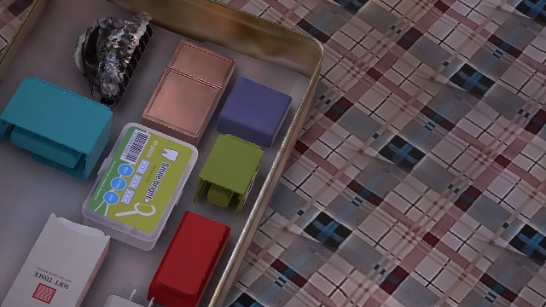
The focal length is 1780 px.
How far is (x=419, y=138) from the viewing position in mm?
1251

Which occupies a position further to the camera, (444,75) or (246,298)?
(444,75)

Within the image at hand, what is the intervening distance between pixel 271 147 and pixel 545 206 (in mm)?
194

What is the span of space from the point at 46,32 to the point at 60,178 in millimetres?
114

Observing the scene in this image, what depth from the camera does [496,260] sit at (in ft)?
3.943

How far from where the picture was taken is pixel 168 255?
1.128 metres

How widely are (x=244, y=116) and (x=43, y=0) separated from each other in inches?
6.36

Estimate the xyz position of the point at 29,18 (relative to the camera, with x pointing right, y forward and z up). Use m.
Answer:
(-0.164, 1.201, 0.091)

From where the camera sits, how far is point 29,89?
117.5cm

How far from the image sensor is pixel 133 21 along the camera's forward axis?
122.7cm

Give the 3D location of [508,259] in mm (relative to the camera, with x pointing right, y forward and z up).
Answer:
(159, 1203, -72)

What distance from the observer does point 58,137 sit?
3.796 feet

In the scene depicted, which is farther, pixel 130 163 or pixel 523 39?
pixel 523 39

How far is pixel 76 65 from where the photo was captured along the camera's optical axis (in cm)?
120.9

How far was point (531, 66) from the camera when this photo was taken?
1294 mm

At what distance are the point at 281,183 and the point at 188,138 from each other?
72mm

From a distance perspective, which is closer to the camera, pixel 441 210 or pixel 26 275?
pixel 26 275
